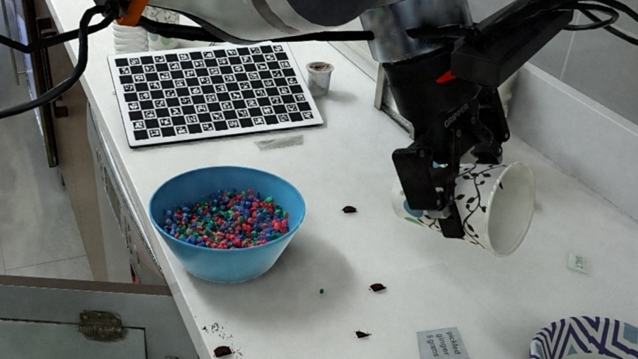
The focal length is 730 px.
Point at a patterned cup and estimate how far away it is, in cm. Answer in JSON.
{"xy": [480, 208], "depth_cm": 64.1}
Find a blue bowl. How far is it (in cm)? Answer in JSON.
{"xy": [219, 266], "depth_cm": 77.0}
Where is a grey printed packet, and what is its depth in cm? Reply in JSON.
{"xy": [431, 345], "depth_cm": 73.0}
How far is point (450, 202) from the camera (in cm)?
64.4
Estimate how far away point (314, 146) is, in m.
1.07
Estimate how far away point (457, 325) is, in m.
0.76
